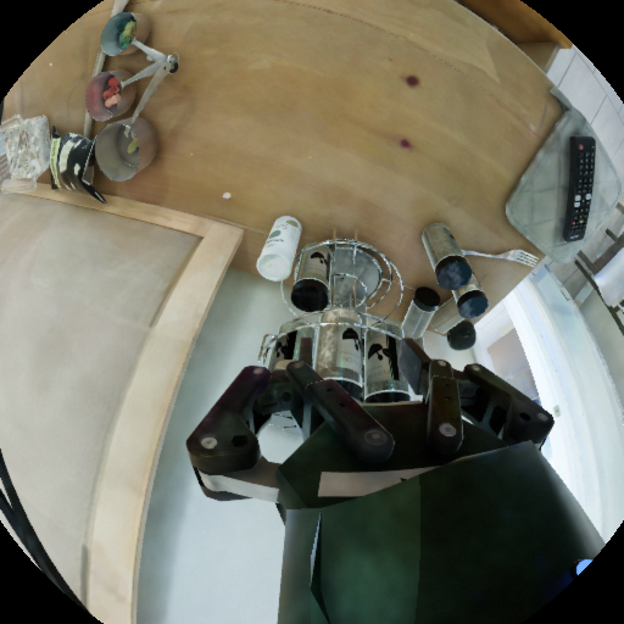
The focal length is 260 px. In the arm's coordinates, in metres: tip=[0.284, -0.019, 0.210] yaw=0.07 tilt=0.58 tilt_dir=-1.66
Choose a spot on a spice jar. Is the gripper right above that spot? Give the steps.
Spice jar: at (439, 243)
Going straight down, the gripper lands at: (352, 205)
Gap right in the picture ≈ 0.110 m
Gap up in the picture ≈ -0.010 m
Picture right, in the arm's axes = (cos(yaw), sin(yaw)) = (cos(0.07), sin(0.07)) = (0.998, 0.070)
Picture up, in the arm's axes = (-sin(yaw), cos(yaw)) = (-0.070, 0.998)
Move = gap right × picture right + gap up × picture up = 0.110 × (0.998, 0.070) + (-0.010) × (-0.070, 0.998) = (0.110, -0.002) m
Goal = tip + move = (0.284, -0.019) + (0.110, -0.002) = (0.394, -0.021) m
Distance to move = √(0.110² + (-0.002)²) = 0.110 m
Lined up (within 0.02 m)? 0.110 ≥ 0.02, so no
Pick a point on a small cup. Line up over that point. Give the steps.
Small cup: at (100, 116)
Going straight down, the gripper lands at: (352, 205)
Gap right in the picture ≈ -0.336 m
Gap up in the picture ≈ 0.161 m
Picture right, in the arm's axes = (cos(yaw), sin(yaw)) = (cos(0.07), sin(0.07)) = (0.998, 0.070)
Picture up, in the arm's axes = (-sin(yaw), cos(yaw)) = (-0.070, 0.998)
Move = gap right × picture right + gap up × picture up = -0.336 × (0.998, 0.070) + 0.161 × (-0.070, 0.998) = (-0.347, 0.137) m
Goal = tip + move = (0.284, -0.019) + (-0.347, 0.137) = (-0.063, 0.118) m
Distance to move = √((-0.347)² + 0.137²) = 0.373 m
Lined up already (within 0.02 m)? 0.373 ≥ 0.02, so no
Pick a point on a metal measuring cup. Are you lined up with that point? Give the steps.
Metal measuring cup: at (111, 162)
Going straight down, the gripper lands at: (352, 205)
Gap right in the picture ≈ -0.335 m
Gap up in the picture ≈ 0.087 m
Picture right, in the arm's axes = (cos(yaw), sin(yaw)) = (cos(0.07), sin(0.07)) = (0.998, 0.070)
Picture up, in the arm's axes = (-sin(yaw), cos(yaw)) = (-0.070, 0.998)
Move = gap right × picture right + gap up × picture up = -0.335 × (0.998, 0.070) + 0.087 × (-0.070, 0.998) = (-0.340, 0.063) m
Goal = tip + move = (0.284, -0.019) + (-0.340, 0.063) = (-0.056, 0.044) m
Distance to move = √((-0.340)² + 0.063²) = 0.346 m
Lined up (within 0.02 m)? 0.346 ≥ 0.02, so no
